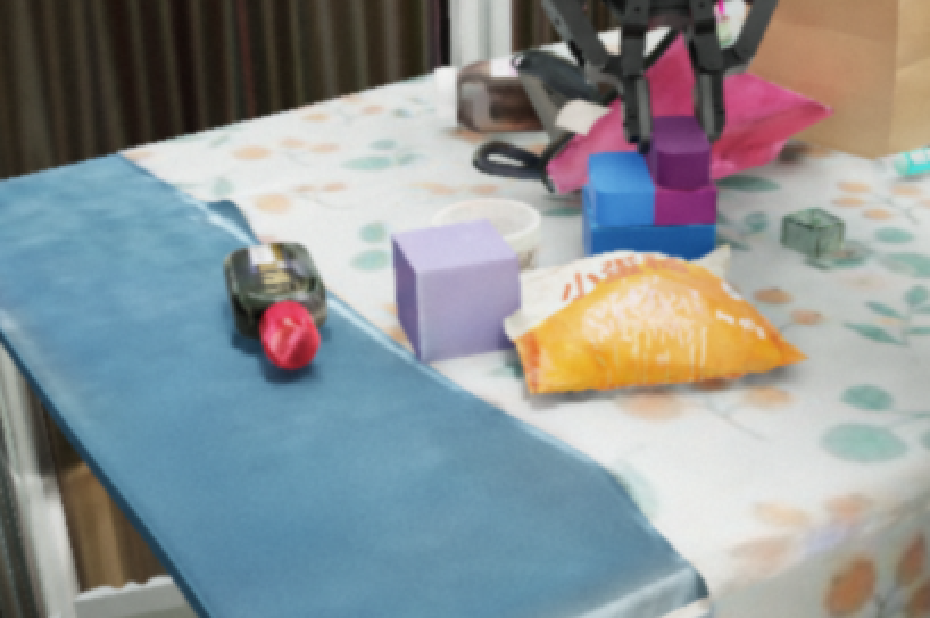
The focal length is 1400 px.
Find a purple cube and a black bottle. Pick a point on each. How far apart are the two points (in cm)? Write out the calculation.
Purple cube: at (444, 314), depth ≈ 68.6 cm
Black bottle: at (285, 269), depth ≈ 74.1 cm
Difference in the image plane ≈ 8.1 cm
Depth difference = 74.1 − 68.6 = 5.5 cm
Straight-line distance = √(difference in the image plane² + depth difference²) = √(8.1² + 5.5²) = 9.8 cm
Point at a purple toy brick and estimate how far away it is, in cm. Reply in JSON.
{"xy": [674, 180], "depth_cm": 71.8}
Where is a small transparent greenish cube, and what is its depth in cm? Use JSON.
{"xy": [801, 228], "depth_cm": 75.8}
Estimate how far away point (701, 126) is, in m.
0.74
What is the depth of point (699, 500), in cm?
57.0
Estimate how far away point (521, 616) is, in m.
0.52
